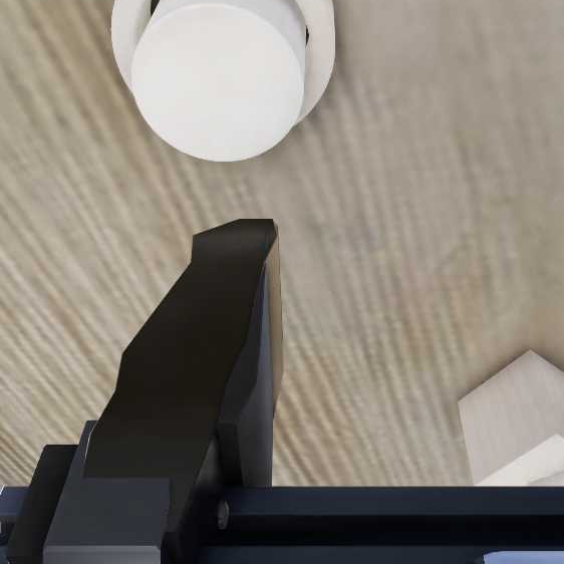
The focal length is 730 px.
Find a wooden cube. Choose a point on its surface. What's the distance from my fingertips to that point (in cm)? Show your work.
Where the fingertips would meet: pixel (455, 284), depth ~ 10.3 cm
Wooden cube: pixel (511, 411), depth ~ 19.5 cm
Forward = object depth - fingertip depth = 19.5 - 10.3 = 9.2 cm
Right of the fingertips ~ 3.2 cm
Down from the fingertips ~ 4.0 cm
Straight-line distance = sqrt(forward**2 + right**2 + down**2) = sqrt(9.2**2 + 3.2**2 + 4.0**2) = 10.5 cm
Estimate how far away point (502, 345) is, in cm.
20.2
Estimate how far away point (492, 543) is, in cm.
6.8
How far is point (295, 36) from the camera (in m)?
0.123
